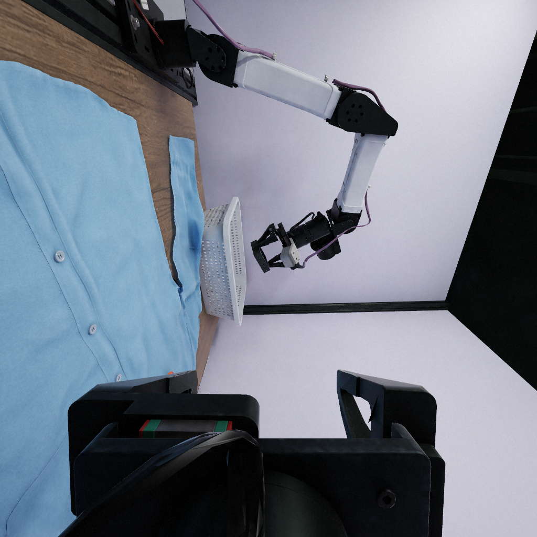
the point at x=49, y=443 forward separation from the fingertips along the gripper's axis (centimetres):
4.4
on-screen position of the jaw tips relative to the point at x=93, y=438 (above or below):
above
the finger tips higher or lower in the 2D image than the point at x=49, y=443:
higher
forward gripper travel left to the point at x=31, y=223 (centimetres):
4.5
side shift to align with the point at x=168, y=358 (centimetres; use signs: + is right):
-19.2
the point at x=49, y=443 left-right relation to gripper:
left
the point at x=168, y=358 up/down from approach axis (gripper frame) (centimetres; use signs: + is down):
11.6
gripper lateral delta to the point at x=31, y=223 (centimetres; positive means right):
-20.1
